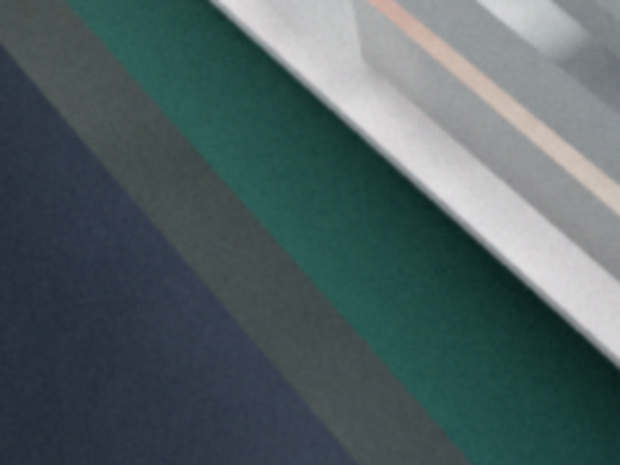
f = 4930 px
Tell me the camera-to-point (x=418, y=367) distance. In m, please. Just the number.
0.588
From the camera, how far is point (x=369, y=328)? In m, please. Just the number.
0.594
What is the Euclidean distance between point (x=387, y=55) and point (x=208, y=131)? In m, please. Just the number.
0.025
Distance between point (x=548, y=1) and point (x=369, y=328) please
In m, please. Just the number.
0.045
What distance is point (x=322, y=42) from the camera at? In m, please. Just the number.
0.630
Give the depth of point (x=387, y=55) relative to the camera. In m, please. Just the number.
0.618
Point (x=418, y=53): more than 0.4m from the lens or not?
yes
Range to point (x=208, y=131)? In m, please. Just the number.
0.624
